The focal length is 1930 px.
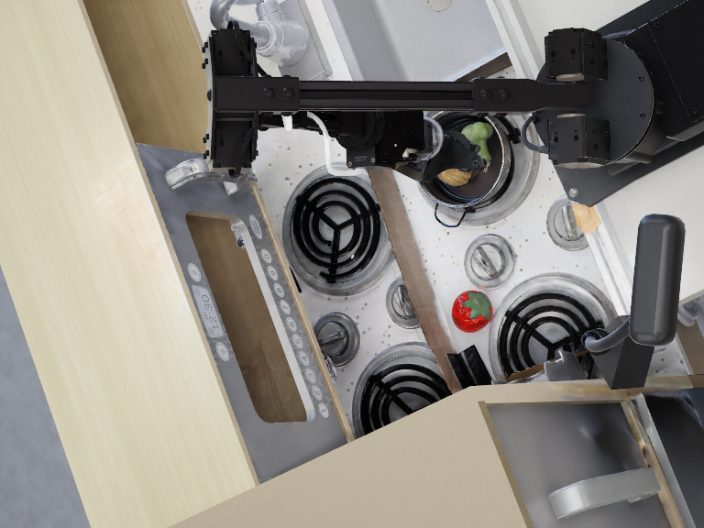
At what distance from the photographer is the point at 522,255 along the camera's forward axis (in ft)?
6.118

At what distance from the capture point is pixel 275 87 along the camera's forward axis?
4.538ft

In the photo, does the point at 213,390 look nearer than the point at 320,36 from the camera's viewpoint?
Yes

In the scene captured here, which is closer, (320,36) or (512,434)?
(512,434)

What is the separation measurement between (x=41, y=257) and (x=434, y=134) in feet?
1.181

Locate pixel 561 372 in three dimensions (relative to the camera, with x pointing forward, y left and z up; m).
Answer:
(1.566, -0.170, -0.088)

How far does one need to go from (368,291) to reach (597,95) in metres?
0.540

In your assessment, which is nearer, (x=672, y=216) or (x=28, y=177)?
(x=672, y=216)

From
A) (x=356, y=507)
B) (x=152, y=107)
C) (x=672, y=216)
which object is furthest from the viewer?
(x=152, y=107)

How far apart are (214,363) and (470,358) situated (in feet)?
1.343

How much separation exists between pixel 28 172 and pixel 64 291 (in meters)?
0.108

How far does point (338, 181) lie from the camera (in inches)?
76.61

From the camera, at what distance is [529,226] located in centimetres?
186.2

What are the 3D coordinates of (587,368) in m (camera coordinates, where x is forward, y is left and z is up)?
(1.810, -0.221, -0.099)

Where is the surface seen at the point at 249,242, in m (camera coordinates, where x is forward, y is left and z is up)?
(1.695, 0.090, 0.019)

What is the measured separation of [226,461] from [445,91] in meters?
0.349

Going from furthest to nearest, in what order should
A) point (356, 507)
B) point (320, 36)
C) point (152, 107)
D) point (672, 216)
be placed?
point (320, 36) > point (152, 107) > point (356, 507) > point (672, 216)

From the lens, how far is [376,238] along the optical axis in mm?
1923

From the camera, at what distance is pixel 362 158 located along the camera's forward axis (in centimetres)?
158.6

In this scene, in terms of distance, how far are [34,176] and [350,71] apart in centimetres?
44.0

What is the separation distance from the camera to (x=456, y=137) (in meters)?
1.754

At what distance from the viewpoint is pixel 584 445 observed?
1.521 m

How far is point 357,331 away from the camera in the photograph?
76.66 inches
